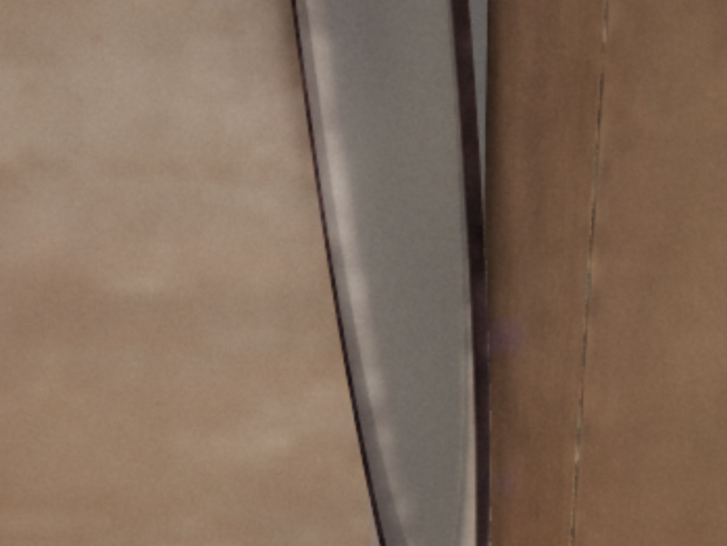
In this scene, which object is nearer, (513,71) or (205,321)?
(513,71)

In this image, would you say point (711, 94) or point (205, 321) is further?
point (205, 321)

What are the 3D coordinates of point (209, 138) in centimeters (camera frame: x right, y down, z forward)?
(-6.3, -5.5, 43.6)

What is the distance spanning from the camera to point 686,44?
0.481 ft

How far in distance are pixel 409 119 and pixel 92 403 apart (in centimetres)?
36.0

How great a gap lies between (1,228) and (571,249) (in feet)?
1.110

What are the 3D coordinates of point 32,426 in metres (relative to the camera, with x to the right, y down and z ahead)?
(-0.149, 0.069, 0.487)

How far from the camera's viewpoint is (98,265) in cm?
45.6

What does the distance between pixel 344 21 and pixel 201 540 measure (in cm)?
35.4

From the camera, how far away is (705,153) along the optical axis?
0.506 ft

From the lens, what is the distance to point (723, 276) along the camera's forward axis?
164 mm

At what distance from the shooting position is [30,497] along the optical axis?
0.503m

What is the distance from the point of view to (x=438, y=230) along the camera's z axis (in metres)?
0.144

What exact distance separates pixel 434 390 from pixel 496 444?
1.5 cm

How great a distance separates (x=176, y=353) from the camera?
0.477 metres

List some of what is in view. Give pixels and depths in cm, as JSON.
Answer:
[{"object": "plate", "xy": [369, 149], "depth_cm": 21.8}]

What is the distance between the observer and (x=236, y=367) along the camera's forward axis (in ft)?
1.586
